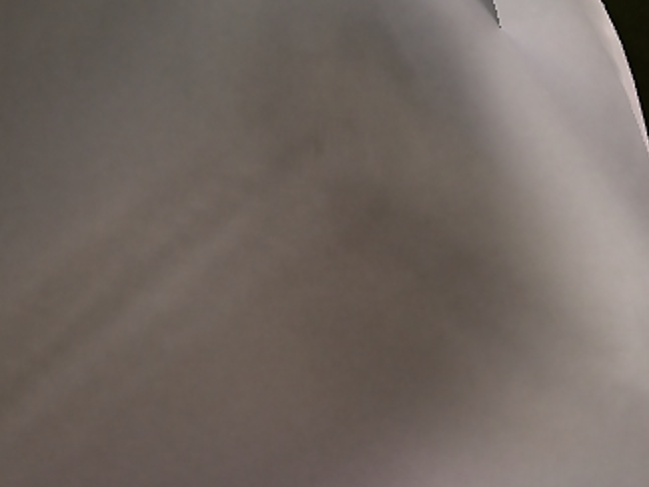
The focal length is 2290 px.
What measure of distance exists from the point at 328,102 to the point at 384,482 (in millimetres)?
42

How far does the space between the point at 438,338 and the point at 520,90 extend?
1.65 inches

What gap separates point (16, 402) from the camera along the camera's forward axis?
243 millimetres

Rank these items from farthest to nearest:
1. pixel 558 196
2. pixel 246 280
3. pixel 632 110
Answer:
pixel 632 110
pixel 558 196
pixel 246 280

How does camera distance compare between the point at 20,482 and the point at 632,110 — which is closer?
the point at 20,482

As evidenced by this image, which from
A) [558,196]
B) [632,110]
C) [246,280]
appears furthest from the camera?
[632,110]

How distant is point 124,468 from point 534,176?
0.176 feet

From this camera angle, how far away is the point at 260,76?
0.785 ft

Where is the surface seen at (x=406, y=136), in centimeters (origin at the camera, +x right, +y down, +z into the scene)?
(0.8, -1.1, 23.1)

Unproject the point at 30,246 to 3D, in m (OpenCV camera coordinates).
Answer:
(-0.033, 0.000, 0.259)

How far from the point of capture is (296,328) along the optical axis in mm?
231

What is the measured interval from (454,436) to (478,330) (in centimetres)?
1.3

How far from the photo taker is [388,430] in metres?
0.24

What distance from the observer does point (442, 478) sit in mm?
242

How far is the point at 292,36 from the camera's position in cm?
24.2

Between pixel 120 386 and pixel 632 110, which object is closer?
pixel 120 386

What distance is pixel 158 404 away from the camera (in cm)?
23.7

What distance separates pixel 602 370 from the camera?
0.24m

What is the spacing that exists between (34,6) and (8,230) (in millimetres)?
41

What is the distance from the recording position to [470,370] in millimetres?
234

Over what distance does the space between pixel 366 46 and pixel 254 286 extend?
1.14 inches

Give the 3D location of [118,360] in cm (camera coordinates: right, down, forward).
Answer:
(-2.1, 1.2, 23.6)
